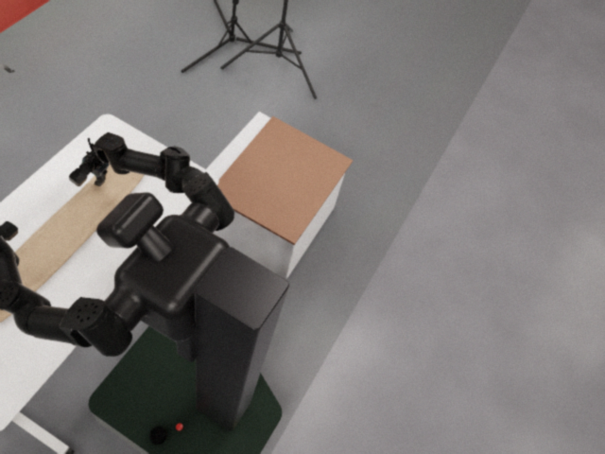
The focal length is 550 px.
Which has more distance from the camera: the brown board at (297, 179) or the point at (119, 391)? The brown board at (297, 179).
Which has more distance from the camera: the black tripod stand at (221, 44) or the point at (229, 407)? The black tripod stand at (221, 44).
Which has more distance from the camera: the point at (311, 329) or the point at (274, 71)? The point at (274, 71).
